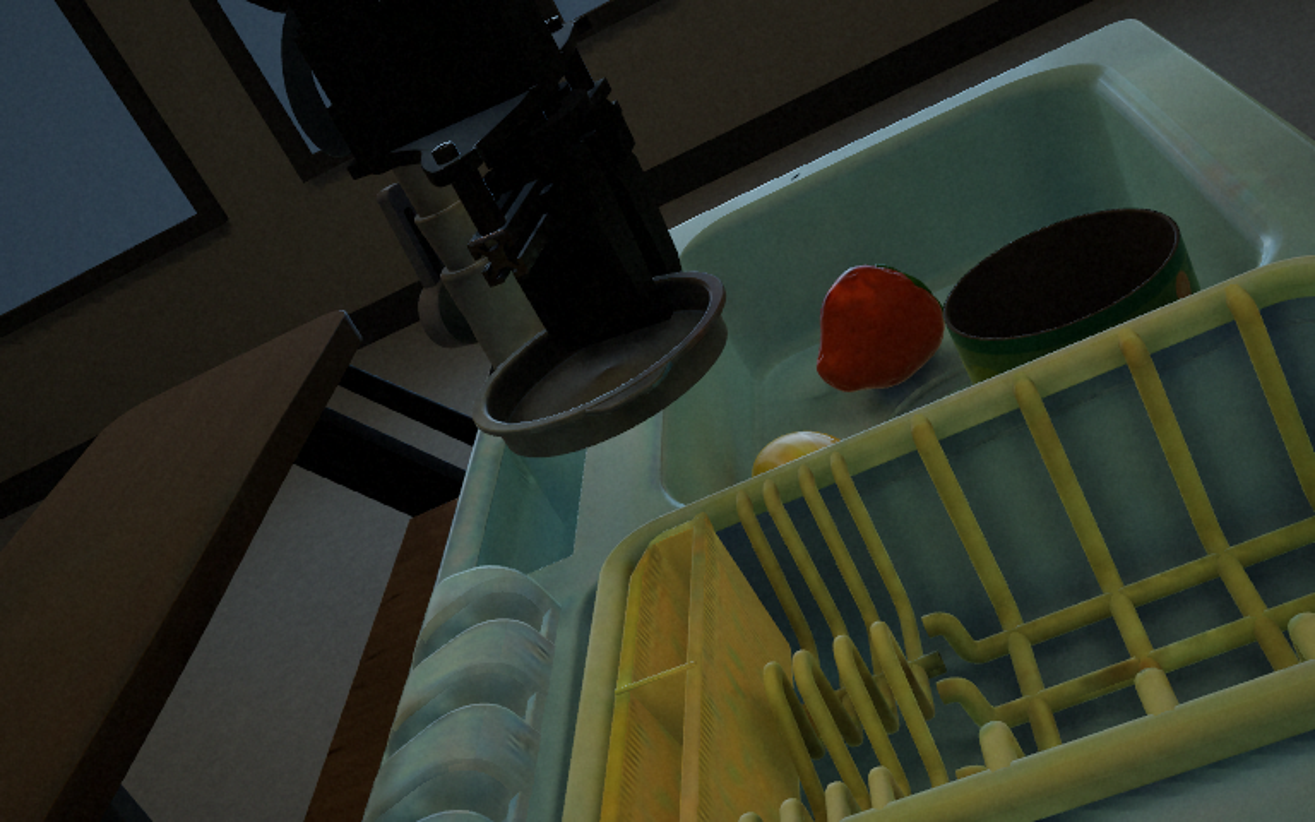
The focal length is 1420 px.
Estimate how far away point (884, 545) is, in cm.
33.9
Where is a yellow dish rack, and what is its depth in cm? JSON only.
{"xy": [668, 603], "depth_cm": 32.7}
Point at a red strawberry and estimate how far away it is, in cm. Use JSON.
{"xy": [892, 334], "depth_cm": 46.6}
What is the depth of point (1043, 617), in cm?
32.5
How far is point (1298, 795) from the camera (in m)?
0.20
